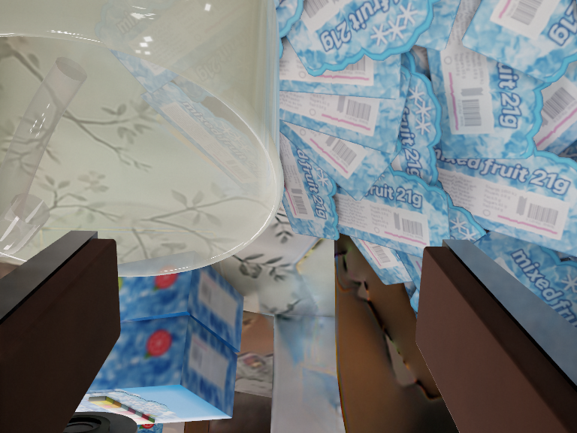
### How far is pixel (x=456, y=164) laterally from where the fingertips are (meters)?
0.128 m to the right.

### Determine the axial distance between the fingertips and pixel (x=554, y=273). Answer in meters.
Approximately 0.306 m.

### Does pixel (x=554, y=273) lie left or right of the jaws?
Right.

